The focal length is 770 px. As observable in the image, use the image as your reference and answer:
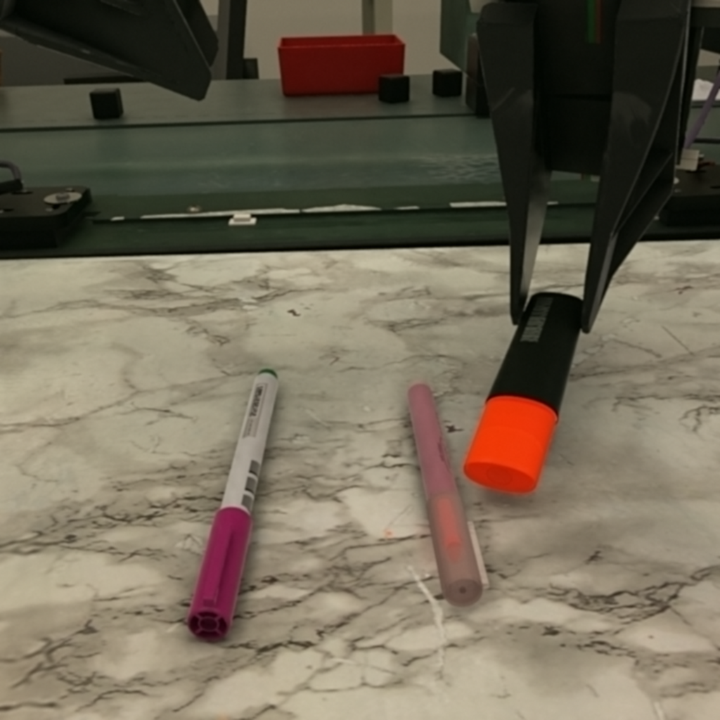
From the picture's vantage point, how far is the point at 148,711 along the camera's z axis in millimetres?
200

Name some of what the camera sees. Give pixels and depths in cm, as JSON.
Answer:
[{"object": "pink pen cap", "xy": [452, 569], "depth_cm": 22.5}, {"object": "black highlighter pen", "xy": [543, 344], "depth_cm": 30.1}, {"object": "orange pen cap", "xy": [505, 467], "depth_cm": 25.7}, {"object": "small black cube", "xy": [106, 101], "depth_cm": 86.8}, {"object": "white pen", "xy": [235, 495], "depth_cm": 26.0}, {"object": "magenta pen cap", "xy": [229, 541], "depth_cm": 23.8}]

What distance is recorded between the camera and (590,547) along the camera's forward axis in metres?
0.251

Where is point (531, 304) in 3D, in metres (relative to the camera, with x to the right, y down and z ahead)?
(0.073, -0.024, 0.325)

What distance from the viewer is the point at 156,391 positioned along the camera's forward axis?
0.345m

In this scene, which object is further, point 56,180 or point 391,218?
point 56,180

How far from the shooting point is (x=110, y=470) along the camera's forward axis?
294 mm

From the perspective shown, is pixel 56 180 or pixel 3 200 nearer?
pixel 3 200

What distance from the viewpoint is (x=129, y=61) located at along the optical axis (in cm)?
30.0

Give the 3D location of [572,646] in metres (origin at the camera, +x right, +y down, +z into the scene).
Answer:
(0.060, 0.080, 0.216)

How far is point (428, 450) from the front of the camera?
0.280 m

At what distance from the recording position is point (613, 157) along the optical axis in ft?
0.922

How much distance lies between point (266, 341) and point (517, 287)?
0.134m

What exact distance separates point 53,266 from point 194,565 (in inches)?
11.93

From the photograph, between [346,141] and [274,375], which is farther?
[346,141]

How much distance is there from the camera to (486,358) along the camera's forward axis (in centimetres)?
36.6

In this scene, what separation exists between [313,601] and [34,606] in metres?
0.085

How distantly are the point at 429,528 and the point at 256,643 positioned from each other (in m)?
0.071
